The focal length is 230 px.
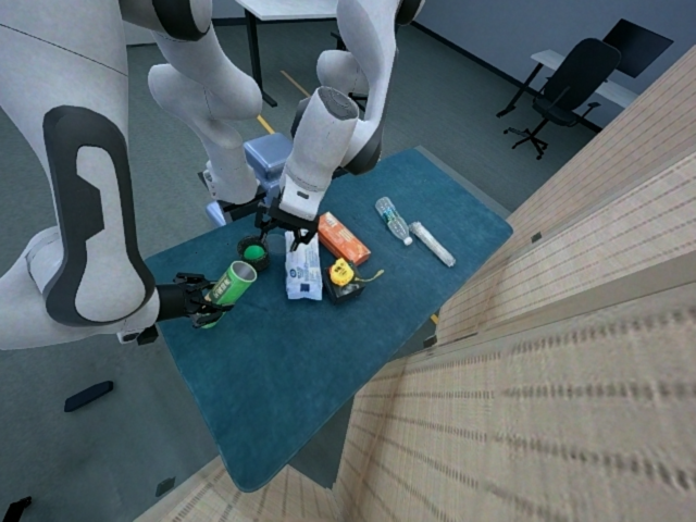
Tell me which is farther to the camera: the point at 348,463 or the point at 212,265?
the point at 348,463

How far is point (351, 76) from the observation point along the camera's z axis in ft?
2.60

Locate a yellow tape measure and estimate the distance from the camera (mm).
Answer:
(342, 275), 688 mm

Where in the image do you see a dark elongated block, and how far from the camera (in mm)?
(73, 404), 1032 mm

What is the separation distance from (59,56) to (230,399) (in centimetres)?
65.0

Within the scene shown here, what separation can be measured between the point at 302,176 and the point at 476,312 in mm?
1160

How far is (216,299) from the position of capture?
554 mm

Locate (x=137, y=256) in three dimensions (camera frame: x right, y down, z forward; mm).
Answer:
(-277, -6, 303)

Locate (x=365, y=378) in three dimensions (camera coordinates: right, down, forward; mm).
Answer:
(51, 338, 660)

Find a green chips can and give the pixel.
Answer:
(237,285)

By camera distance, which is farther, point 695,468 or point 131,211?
point 131,211

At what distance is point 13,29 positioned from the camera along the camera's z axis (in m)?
0.22

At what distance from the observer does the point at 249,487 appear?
50.5 centimetres

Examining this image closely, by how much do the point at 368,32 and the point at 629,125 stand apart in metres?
1.15

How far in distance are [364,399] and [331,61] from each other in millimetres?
1342

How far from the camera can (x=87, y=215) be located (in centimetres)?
25.3

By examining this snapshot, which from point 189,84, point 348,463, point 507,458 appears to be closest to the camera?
point 507,458

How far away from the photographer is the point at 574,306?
308mm

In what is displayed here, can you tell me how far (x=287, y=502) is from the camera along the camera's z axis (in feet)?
2.29

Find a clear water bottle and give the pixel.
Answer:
(387, 212)

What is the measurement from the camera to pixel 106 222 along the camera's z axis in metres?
0.27
